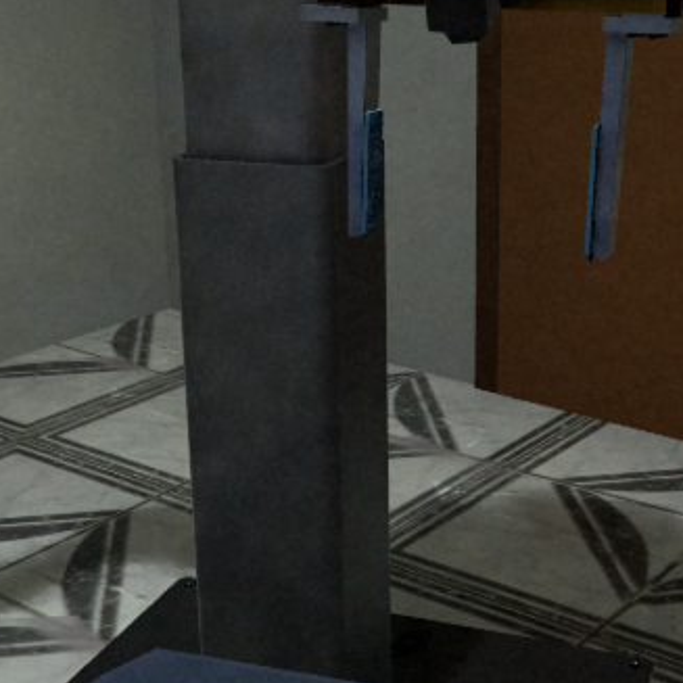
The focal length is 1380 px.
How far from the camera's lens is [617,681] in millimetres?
1431

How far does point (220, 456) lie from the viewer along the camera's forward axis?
1.17 metres

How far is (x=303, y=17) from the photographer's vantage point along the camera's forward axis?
0.57 metres

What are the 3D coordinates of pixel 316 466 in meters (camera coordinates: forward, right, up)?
(1.139, -0.020, -0.103)

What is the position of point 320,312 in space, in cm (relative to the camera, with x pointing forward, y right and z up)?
(109.7, -1.6, 2.3)

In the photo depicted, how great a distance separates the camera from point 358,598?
1.22 m

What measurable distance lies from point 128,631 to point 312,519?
486 mm

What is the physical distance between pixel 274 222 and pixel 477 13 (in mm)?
584

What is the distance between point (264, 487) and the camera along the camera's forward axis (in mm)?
1164

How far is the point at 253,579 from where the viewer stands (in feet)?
3.93

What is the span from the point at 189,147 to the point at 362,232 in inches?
21.23

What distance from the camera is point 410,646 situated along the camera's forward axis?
1.51 meters

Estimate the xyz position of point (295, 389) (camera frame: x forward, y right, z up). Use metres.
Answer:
(1.124, -0.037, -0.039)

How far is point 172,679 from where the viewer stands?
3.078 feet

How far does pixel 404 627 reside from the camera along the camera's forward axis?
154.7 cm
